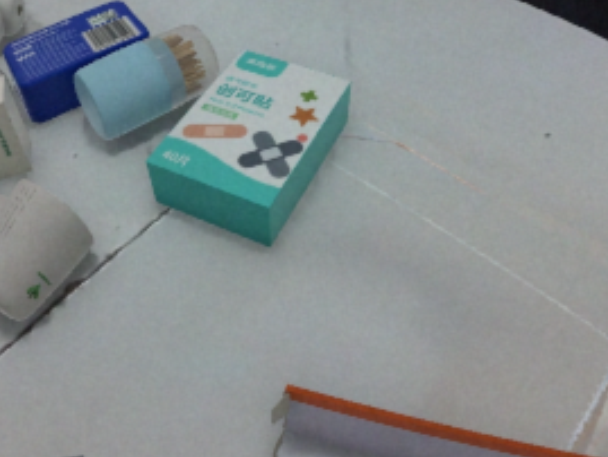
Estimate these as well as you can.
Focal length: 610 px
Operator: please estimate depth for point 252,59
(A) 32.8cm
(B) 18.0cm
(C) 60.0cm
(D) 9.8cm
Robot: (A)
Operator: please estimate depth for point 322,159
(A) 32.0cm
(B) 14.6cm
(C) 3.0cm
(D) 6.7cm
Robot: (A)
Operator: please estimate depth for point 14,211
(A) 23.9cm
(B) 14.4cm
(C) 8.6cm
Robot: (A)
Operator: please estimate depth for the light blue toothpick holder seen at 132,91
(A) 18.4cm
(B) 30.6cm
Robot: (B)
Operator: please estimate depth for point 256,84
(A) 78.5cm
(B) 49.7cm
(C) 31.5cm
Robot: (C)
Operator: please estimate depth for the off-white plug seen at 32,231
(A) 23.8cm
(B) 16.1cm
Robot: (A)
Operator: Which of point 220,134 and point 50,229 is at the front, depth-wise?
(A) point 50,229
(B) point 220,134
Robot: (A)
